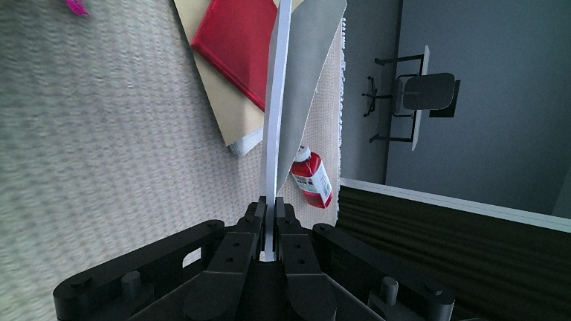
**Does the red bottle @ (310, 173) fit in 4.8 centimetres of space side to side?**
No

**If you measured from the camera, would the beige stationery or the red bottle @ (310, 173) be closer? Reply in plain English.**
Looks like the beige stationery.

